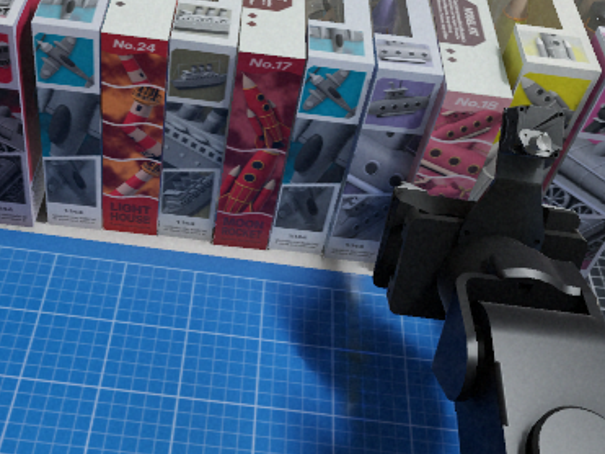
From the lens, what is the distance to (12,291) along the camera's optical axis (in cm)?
55.2

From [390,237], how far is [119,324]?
193 millimetres

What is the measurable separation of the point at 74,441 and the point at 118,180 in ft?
0.57

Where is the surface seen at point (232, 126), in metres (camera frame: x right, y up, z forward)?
(-0.045, 0.064, 0.523)

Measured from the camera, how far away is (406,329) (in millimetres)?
588

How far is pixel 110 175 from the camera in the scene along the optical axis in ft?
1.84

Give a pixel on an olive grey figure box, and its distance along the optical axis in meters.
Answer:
(201, 89), 0.504 meters

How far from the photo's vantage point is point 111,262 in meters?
0.58

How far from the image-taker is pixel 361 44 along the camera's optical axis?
1.642 ft

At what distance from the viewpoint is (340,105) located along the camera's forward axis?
513 millimetres

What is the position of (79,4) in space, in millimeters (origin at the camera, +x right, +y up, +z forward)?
(-135, 135, 484)

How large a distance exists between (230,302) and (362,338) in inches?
3.72

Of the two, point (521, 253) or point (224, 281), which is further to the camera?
point (224, 281)

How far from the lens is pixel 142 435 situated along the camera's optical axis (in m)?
0.50

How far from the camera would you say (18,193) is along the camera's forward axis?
566mm

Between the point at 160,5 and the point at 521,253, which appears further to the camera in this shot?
the point at 160,5

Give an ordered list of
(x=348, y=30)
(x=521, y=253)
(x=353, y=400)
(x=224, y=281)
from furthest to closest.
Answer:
(x=224, y=281) > (x=353, y=400) > (x=348, y=30) > (x=521, y=253)

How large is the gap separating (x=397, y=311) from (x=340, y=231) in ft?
0.40

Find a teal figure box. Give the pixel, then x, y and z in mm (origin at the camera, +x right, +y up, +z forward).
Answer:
(66, 64), at (-144, 98, 487)
